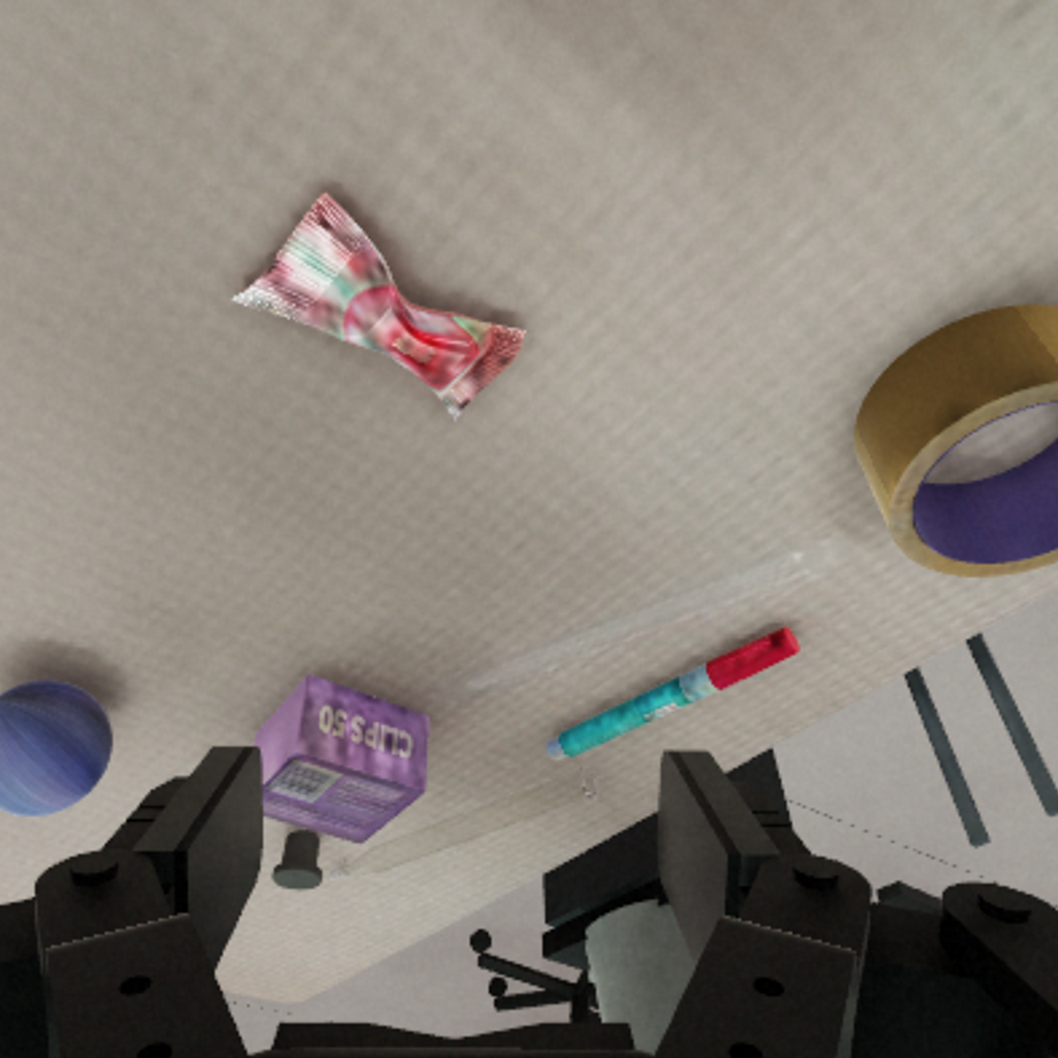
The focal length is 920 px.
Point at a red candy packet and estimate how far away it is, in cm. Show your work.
Pixel: (345, 277)
Opposite edges: (282, 249), (483, 387)
Apparent span = √((483 − 282)² + (387 − 249)²) = 244 px
True span ≈ 8.2 cm
Distance = focal length × true span / apparent span = 920 × 8.2 / 244 = 30.9 cm
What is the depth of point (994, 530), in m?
0.35
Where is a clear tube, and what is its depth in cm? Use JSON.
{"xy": [460, 828], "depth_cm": 54.7}
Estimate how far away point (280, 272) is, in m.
0.29
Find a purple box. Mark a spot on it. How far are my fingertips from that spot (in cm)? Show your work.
Where the fingertips would meet: at (461, 810), depth ≈ 14.7 cm
Purple box: at (307, 755), depth ≈ 42.7 cm
Forward = object depth − fingertip depth = 42.7 − 14.7 = 28.0 cm
Right of the fingertips ≈ -8.2 cm
Down from the fingertips ≈ 6.6 cm
Distance = √(forward² + right² + down²) = √(28.0² + (-8.2)² + 6.6²) = 29.9 cm
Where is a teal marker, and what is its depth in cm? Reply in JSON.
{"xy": [653, 702], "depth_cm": 45.8}
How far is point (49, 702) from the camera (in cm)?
42.7
